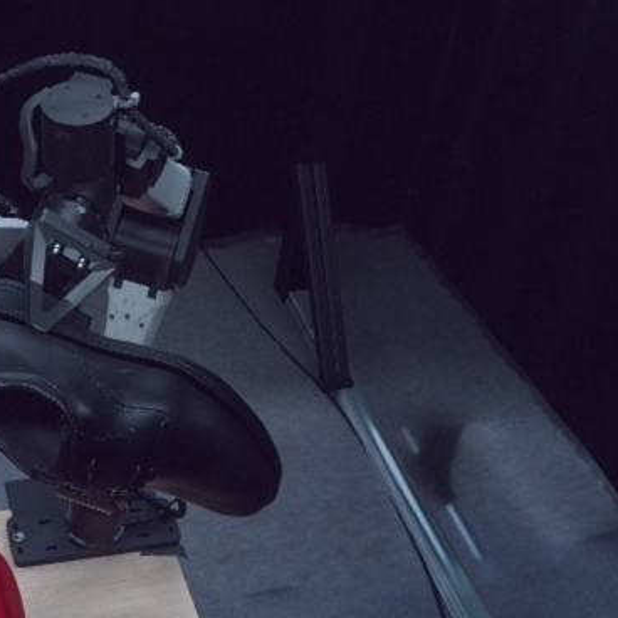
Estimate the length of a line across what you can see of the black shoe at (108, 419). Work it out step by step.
Physical size ≈ 11.7 cm
Edge pixels: (75, 493), (142, 344)
Size in the image = √((142 - 75)² + (493 - 344)²) = 163 px
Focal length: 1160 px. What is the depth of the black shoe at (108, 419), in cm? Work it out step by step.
Distance = focal length × physical size / size in the image = 1160 × 11.7 / 163 = 83.3 cm
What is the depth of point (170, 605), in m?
1.30
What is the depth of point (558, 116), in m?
2.50
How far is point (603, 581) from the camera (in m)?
2.29
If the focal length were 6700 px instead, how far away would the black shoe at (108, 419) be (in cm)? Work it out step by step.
Distance = focal length × physical size / size in the image = 6700 × 11.7 / 163 = 480.9 cm
